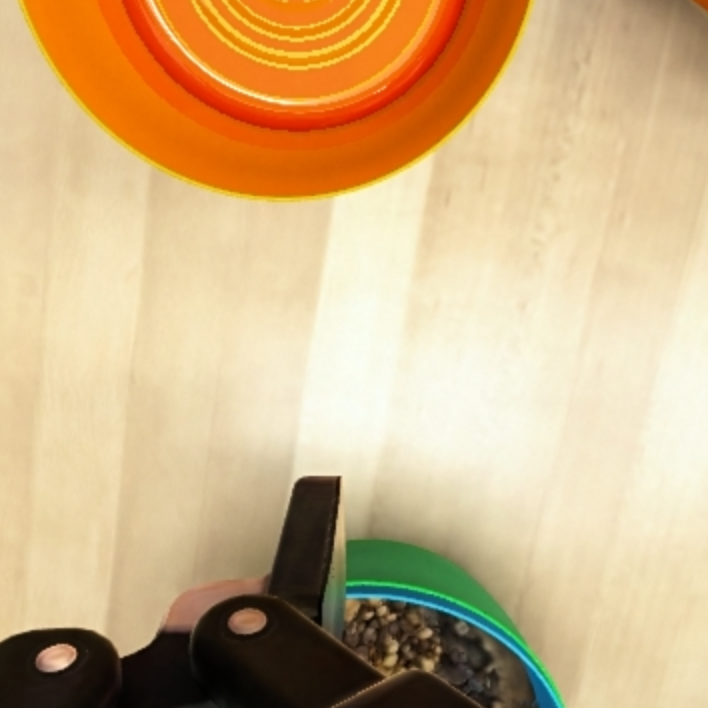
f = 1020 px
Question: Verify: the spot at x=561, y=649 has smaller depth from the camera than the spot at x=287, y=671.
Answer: no

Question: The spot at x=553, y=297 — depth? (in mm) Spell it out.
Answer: three hundred millimetres

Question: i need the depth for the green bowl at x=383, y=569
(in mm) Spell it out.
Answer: two hundred ninety millimetres

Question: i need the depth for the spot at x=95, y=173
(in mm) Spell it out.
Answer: two hundred ninety-five millimetres

